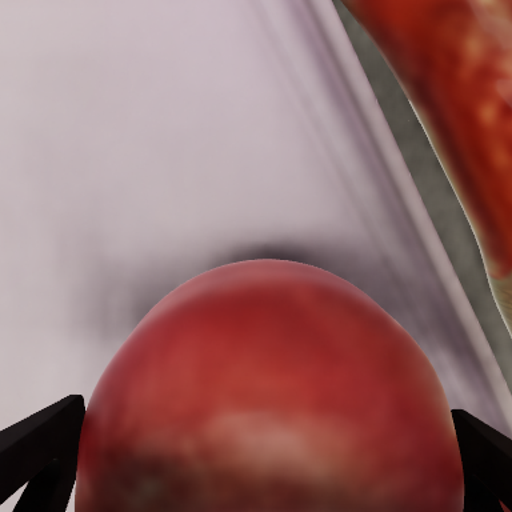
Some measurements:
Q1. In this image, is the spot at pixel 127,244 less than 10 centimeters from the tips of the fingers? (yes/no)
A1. yes

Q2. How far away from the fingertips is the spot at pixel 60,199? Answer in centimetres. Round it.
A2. roughly 8 centimeters

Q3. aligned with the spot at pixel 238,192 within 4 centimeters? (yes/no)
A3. no

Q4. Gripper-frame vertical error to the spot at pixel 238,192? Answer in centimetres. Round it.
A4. 5 centimeters up

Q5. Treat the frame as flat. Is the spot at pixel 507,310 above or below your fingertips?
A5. above

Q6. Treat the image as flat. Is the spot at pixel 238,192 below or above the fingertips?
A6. above

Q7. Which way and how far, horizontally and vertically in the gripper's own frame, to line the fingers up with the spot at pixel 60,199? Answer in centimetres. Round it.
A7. 6 centimeters to the left; 5 centimeters up

